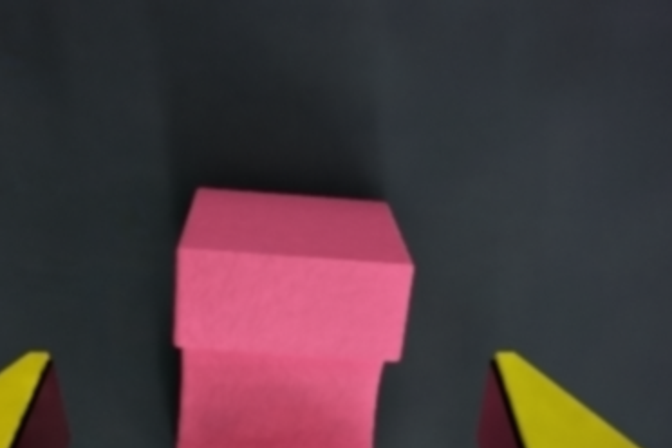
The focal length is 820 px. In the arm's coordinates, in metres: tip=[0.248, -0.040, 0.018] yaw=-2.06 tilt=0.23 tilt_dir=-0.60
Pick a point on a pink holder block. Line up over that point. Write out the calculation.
Pink holder block: at (286, 432)
Spot straight below the gripper: (273, 350)
Gap right in the picture ~ 0.002 m
Gap up in the picture ~ -0.029 m
Picture right, in the arm's axes = (cos(yaw), sin(yaw)) = (cos(-2.06), sin(-2.06)) = (-0.470, -0.883)
Picture up, in the arm's axes = (-sin(yaw), cos(yaw)) = (0.883, -0.470)
Move = gap right * picture right + gap up * picture up = 0.002 * (-0.470, -0.883) + (-0.029) * (0.883, -0.470) = (-0.027, 0.012) m
Goal = tip + move = (0.248, -0.040) + (-0.027, 0.012) = (0.221, -0.028) m
Distance to move = sqrt((-0.027)**2 + 0.012**2) = 0.030 m
Lined up before the move (within 0.02 m)? 0.030 >= 0.02, so no
